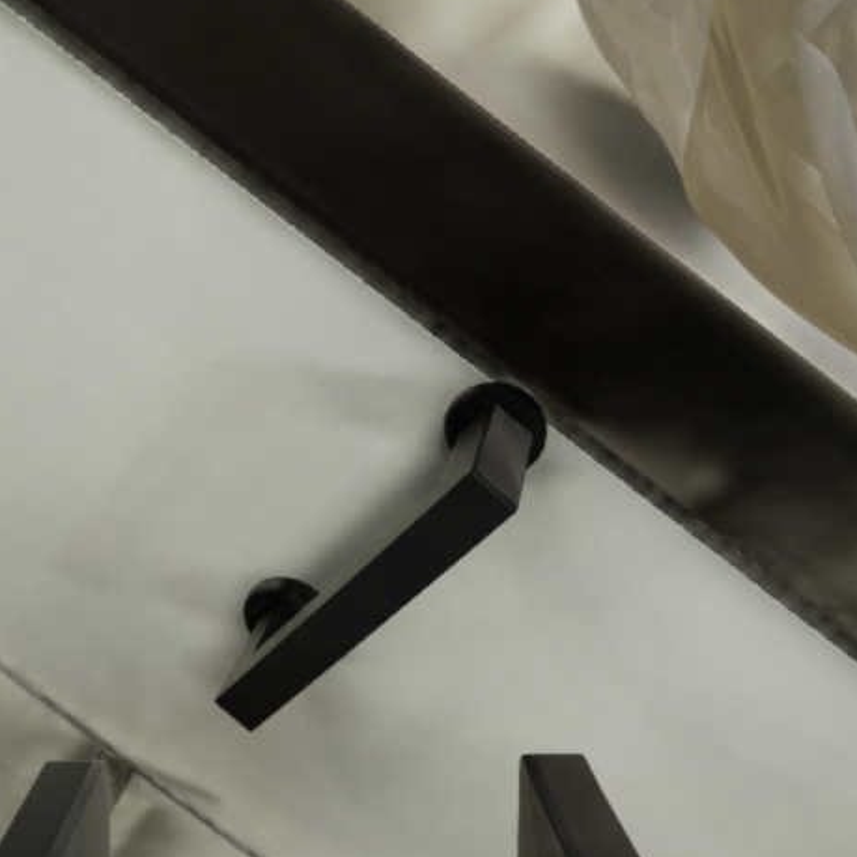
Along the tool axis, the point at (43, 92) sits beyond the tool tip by 3.4 inches.
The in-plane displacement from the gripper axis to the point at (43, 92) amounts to 2.2 inches left and 4.0 inches up.
